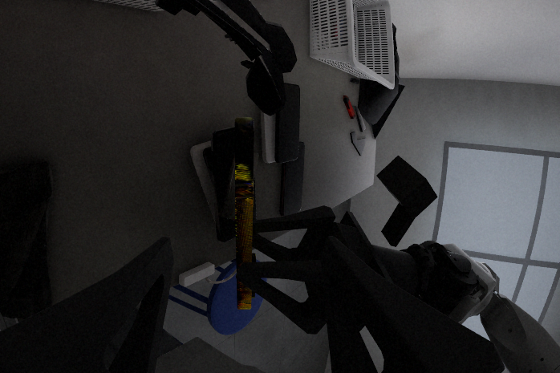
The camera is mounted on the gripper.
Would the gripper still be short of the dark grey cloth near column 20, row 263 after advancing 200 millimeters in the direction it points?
Nope.
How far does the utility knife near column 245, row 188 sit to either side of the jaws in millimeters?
3 millimeters left.
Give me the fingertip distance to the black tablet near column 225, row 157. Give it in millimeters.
304 millimeters.
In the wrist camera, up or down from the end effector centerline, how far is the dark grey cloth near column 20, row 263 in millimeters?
113 millimeters down.
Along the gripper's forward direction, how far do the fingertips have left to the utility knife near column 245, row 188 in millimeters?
63 millimeters.
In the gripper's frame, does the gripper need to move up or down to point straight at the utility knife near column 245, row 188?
Down.
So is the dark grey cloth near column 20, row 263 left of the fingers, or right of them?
Left.
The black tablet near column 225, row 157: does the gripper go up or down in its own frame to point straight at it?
Down.
